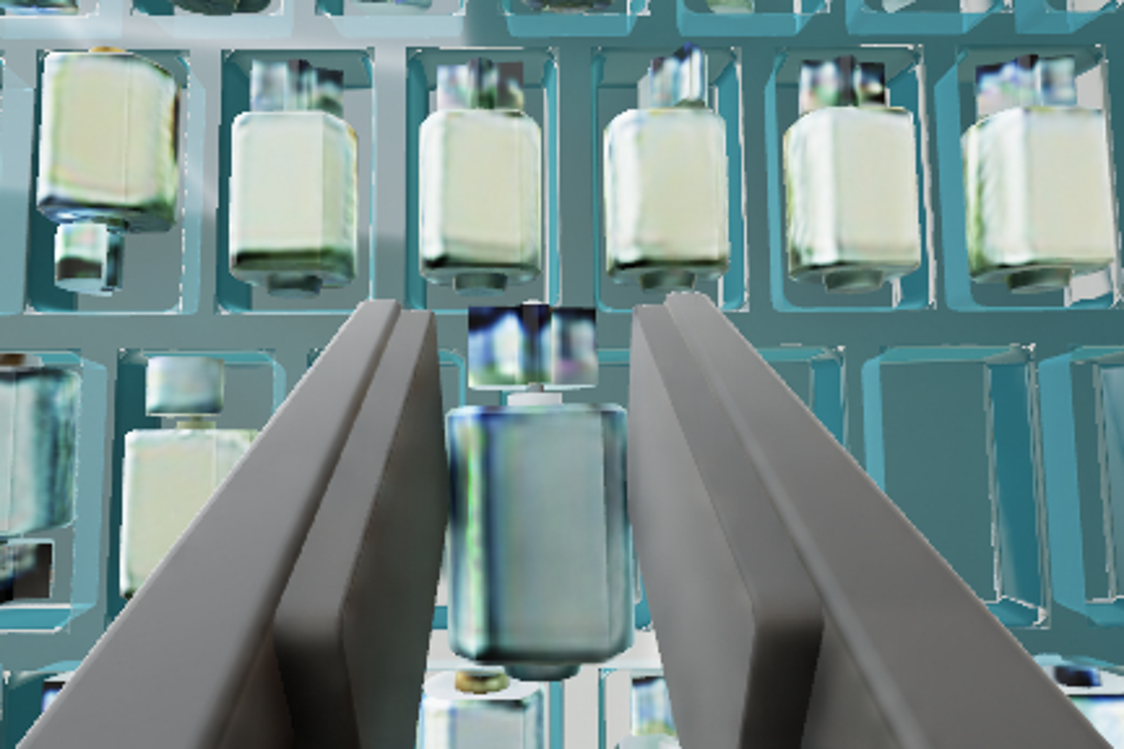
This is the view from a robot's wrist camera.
[INFO] the cream rectangular block at <485, 243> grasp width: 1.9 centimetres
[INFO] the cream rectangular block at <485, 243> distance from lens: 11.4 centimetres
[INFO] the cream rectangular block at <485, 243> major axis length: 4.0 centimetres
[INFO] the blue-grey rectangular block at <526, 466> z distance from camera: 7.3 centimetres
